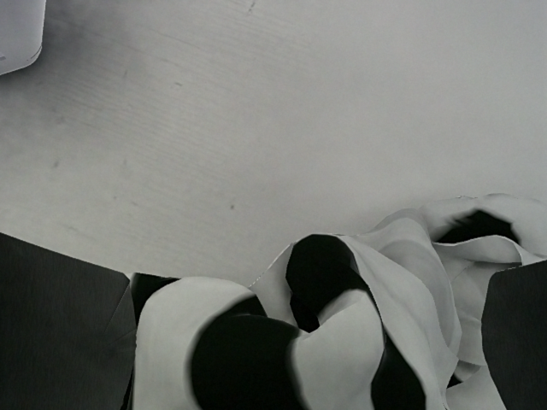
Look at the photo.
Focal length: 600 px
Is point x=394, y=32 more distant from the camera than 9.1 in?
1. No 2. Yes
2
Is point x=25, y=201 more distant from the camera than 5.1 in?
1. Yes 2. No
1
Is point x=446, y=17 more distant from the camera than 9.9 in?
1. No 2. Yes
2
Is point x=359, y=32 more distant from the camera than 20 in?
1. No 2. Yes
1
